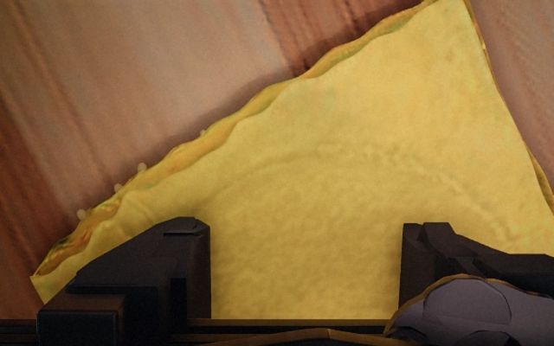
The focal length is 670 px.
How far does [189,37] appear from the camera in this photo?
0.142 m

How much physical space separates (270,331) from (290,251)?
41 millimetres

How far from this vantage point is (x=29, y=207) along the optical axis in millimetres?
148

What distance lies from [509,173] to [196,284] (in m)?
0.068

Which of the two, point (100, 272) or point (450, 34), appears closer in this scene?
point (100, 272)

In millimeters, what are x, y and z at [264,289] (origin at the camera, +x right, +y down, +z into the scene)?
(-3, 25, 143)

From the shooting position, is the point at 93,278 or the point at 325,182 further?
the point at 325,182

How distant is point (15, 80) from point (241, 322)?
3.08 inches

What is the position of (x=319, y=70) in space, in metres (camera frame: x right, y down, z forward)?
(0.009, -0.021, 0.134)

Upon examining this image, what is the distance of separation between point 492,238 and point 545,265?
4.4 cm

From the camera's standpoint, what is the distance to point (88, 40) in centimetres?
14.2

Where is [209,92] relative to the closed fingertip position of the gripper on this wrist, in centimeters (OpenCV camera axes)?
(-2.0, -4.1, 0.0)

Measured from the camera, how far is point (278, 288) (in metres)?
0.143

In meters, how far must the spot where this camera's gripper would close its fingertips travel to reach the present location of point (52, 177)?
0.060

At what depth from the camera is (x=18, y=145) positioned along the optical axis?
0.479 ft

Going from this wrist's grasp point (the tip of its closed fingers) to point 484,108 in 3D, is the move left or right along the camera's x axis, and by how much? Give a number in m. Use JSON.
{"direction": "right", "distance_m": 0.036}

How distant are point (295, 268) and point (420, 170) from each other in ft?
0.110

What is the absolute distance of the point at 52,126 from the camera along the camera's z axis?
0.477 feet

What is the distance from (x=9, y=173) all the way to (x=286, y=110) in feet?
0.210

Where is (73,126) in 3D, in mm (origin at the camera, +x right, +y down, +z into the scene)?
(-44, -10, 145)

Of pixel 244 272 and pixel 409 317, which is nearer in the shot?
pixel 409 317

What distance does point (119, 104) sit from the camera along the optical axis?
0.474 ft

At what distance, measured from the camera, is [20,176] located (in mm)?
147

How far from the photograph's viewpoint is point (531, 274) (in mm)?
91
